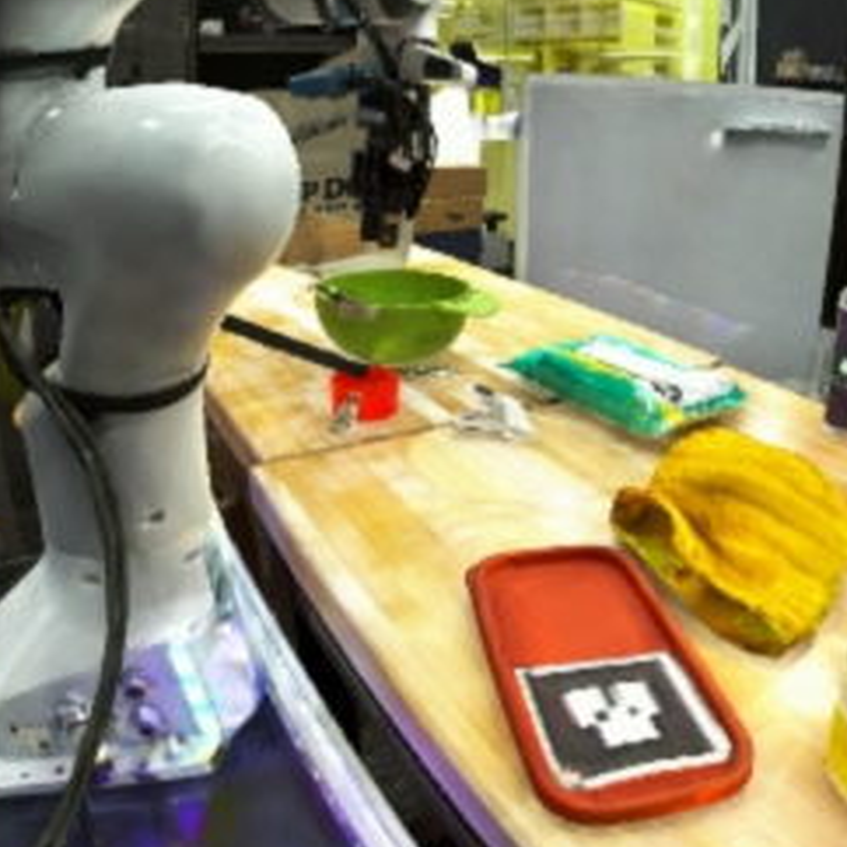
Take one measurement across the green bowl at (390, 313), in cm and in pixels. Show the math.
True span: about 19.1 cm
Opposite edges: (318, 318), (485, 318)
Apparent span = 485 - 318 = 167 px
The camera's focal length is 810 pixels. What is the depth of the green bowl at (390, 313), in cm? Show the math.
Distance from the camera = focal length * true span / apparent span = 810 * 19.1 / 167 = 92.6 cm
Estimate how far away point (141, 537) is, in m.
0.406
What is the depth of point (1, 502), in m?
1.906
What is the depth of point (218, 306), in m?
0.379
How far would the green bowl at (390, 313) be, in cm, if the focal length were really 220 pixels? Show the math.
Distance from the camera = focal length * true span / apparent span = 220 * 19.1 / 167 = 25.2 cm
